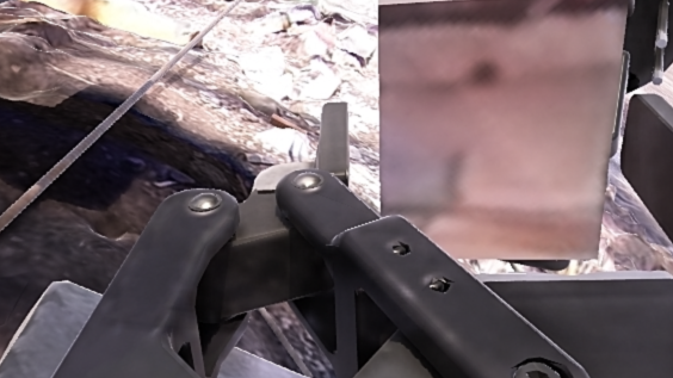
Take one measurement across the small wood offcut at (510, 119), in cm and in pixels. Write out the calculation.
Actual size ≈ 5.4 cm
Endpoints: (379, 119), (614, 119)
Size in the image = 614 - 379 = 235 px
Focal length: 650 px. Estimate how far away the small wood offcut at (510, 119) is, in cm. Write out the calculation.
Distance = focal length * actual size / size in the image = 650 * 5.4 / 235 = 14.9 cm
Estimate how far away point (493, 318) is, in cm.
7.9
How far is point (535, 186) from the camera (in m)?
0.157
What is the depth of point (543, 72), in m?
0.145
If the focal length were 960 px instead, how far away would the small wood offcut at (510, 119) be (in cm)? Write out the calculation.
Distance = focal length * actual size / size in the image = 960 * 5.4 / 235 = 22.1 cm
